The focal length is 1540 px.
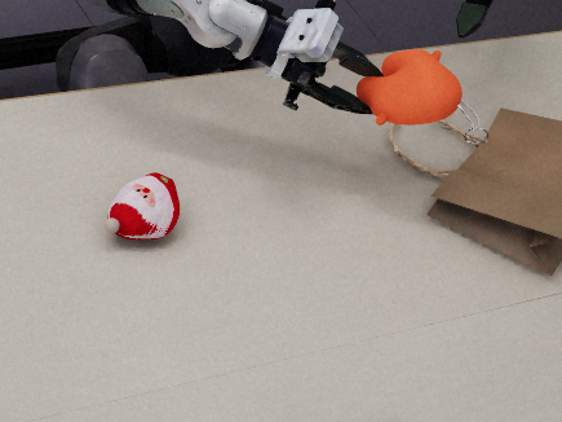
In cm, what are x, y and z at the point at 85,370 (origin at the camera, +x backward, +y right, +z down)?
(-134.8, -16.9, 13.9)

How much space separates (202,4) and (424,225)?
12.81 inches

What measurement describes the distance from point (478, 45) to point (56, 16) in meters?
1.362

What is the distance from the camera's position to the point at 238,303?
145.5 centimetres

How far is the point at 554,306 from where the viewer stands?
1.563 m

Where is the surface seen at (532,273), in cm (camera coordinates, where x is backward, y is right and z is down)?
(-159.3, 26.1, 6.5)

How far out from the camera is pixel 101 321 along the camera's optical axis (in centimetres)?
139.6

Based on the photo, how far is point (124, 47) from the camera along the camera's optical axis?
1.857 m

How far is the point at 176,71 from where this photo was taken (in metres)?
1.927

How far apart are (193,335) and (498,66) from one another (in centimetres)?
64.1

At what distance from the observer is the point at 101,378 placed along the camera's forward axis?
1.345 meters

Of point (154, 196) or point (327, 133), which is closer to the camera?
point (154, 196)

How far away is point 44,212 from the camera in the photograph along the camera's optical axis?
1483mm

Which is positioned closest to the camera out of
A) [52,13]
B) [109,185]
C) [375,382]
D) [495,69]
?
[375,382]

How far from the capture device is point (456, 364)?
4.807ft

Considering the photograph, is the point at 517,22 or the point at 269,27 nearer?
the point at 269,27

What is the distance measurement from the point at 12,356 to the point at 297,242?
332 millimetres
